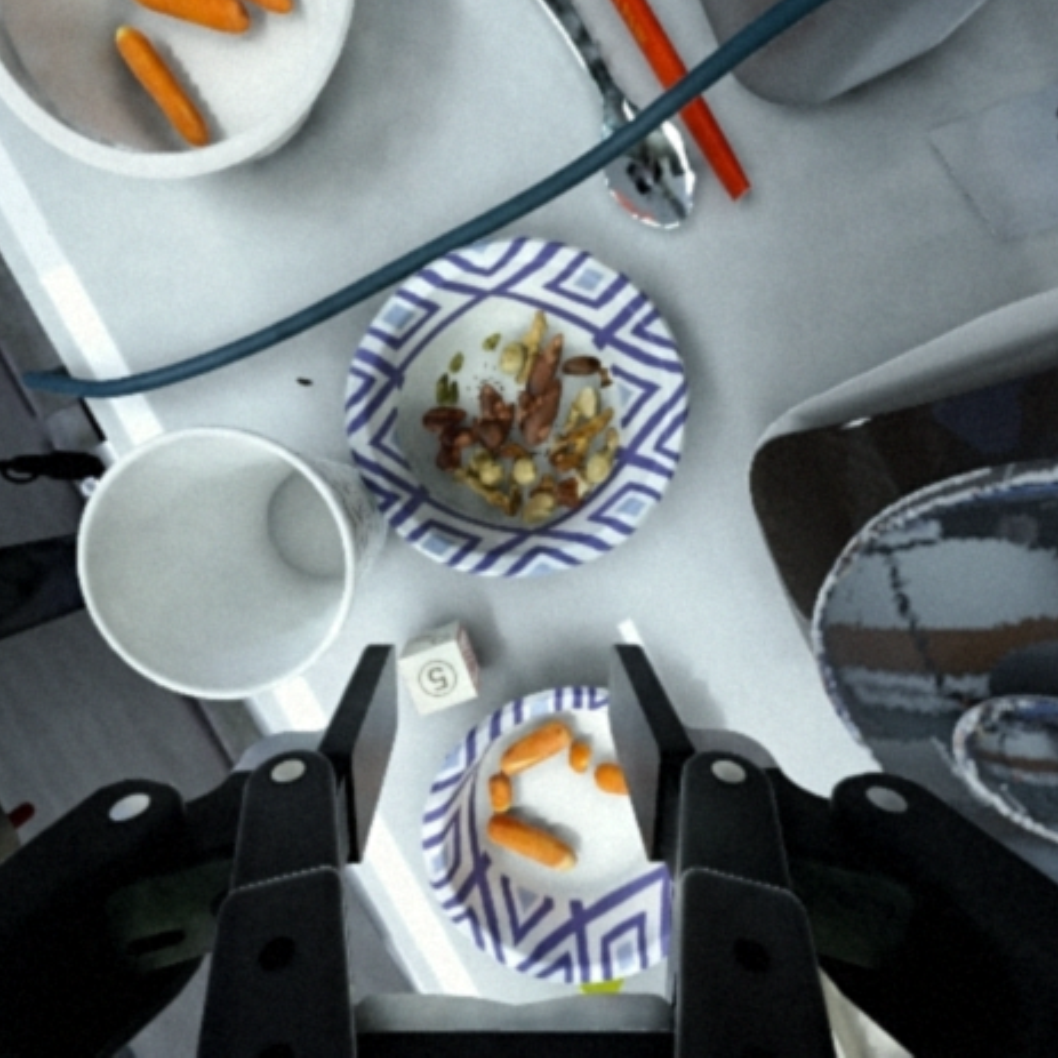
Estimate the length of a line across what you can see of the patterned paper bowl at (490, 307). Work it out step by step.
Actual size ≈ 15.1 cm
Opposite edges: (345, 406), (687, 406)
Size in pixels = 687 − 345 = 342 px
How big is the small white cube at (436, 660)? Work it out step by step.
Actual size ≈ 3.9 cm
Opposite edges: (426, 633), (453, 705)
Size in pixels = √((453 − 426)² + (705 − 633)²) = 77 px
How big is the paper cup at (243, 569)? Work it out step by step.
Actual size ≈ 8.8 cm
Opposite edges: (91, 498), (346, 618)
Size in pixels = √((346 − 91)² + (618 − 498)²) = 282 px
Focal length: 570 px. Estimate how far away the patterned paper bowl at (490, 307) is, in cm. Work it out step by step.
Distance = focal length × actual size ÷ size in pixels = 570 × 15.1 ÷ 342 = 25.2 cm
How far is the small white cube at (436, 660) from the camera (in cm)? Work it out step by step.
Distance = focal length × actual size ÷ size in pixels = 570 × 3.9 ÷ 77 = 28.9 cm
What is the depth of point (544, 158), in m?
0.276
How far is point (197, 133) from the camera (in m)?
0.264
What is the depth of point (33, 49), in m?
0.235
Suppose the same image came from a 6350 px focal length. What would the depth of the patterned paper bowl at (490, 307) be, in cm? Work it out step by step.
Distance = focal length × actual size ÷ size in pixels = 6350 × 15.1 ÷ 342 = 280.4 cm
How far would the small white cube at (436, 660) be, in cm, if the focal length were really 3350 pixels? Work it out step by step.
Distance = focal length × actual size ÷ size in pixels = 3350 × 3.9 ÷ 77 = 169.7 cm
